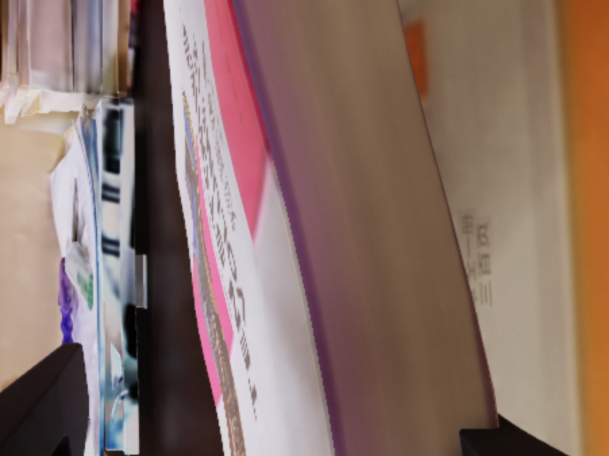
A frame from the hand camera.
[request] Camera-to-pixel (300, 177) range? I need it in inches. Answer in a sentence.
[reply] I'd estimate 3.6 inches.
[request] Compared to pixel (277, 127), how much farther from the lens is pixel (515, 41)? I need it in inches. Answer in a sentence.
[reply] I'd say 3.7 inches.
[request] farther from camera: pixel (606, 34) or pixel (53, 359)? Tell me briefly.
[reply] Pixel (606, 34), I'd say.
